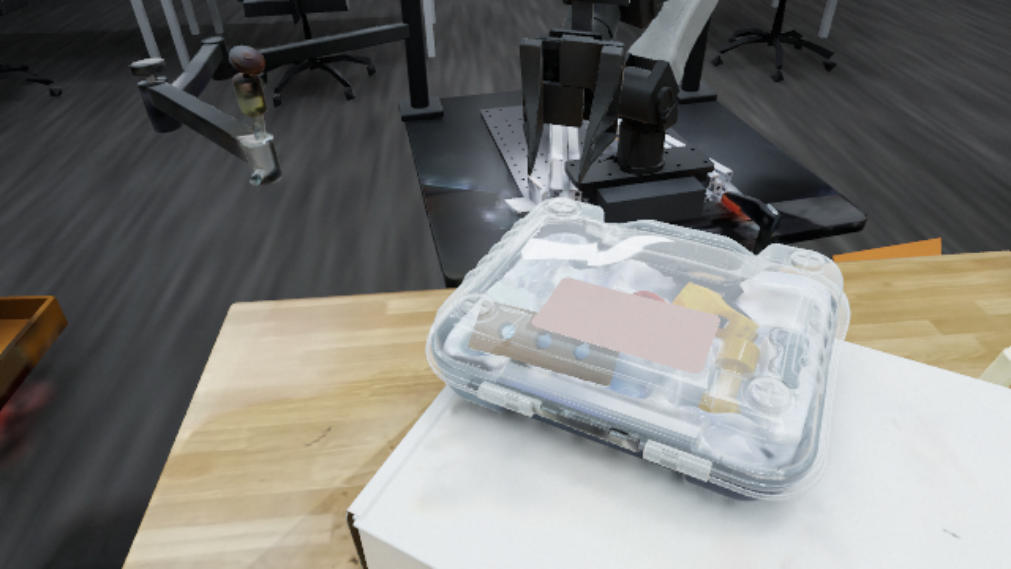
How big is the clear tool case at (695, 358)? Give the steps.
Physical size ≈ 27.5 cm
Edge pixels: (442, 303), (835, 389)
Size in pixels = sqrt((835 - 442)^2 + (389 - 303)^2) = 402 px
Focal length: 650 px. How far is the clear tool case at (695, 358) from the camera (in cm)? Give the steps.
Distance = focal length * physical size / size in pixels = 650 * 27.5 / 402 = 44.5 cm
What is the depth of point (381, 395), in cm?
67.1
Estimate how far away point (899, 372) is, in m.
0.53
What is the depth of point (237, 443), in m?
0.63
